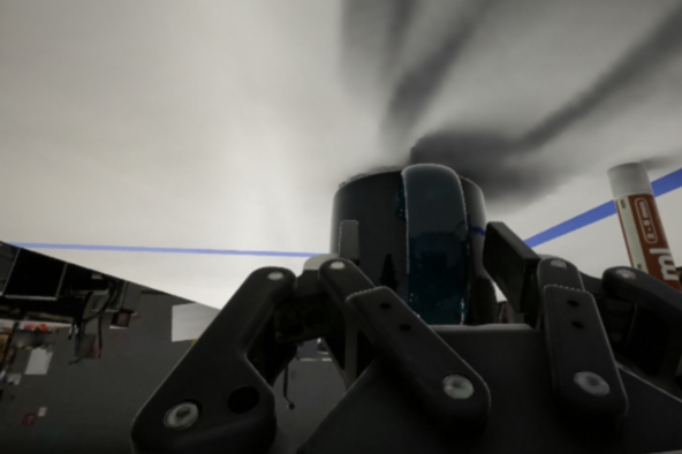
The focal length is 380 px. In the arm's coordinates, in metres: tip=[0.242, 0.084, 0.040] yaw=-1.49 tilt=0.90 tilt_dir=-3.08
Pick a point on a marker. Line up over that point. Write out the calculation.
Marker: at (634, 175)
Spot straight below the gripper: (416, 189)
Error right in the picture ≈ 0.113 m
Error up in the picture ≈ -0.003 m
Picture right, in the arm's axes = (cos(yaw), sin(yaw)) = (cos(-1.49), sin(-1.49)) = (0.081, -0.997)
Picture up, in the arm's axes = (-sin(yaw), cos(yaw)) = (0.997, 0.081)
Move = error right × picture right + error up × picture up = 0.113 × (0.081, -0.997) + (-0.003) × (0.997, 0.081) = (0.006, -0.113) m
Goal = tip + move = (0.242, 0.084) + (0.006, -0.113) = (0.248, -0.029) m
Distance to move = √(0.006² + (-0.113)²) = 0.113 m
Lined up before the move (within 0.02 m)? 0.113 ≥ 0.02, so no
